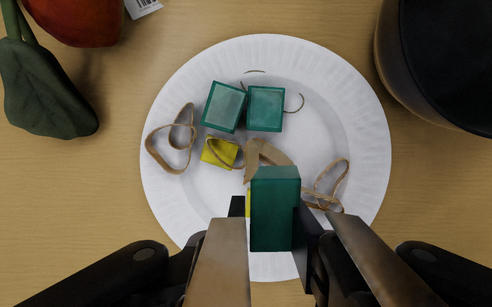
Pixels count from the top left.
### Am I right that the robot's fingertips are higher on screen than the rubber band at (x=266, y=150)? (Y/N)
N

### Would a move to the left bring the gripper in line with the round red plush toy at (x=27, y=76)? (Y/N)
Y

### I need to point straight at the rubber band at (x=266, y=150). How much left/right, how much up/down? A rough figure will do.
1 cm right and 2 cm up

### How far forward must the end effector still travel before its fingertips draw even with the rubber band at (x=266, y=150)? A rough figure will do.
8 cm

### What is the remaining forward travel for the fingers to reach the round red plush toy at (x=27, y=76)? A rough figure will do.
6 cm

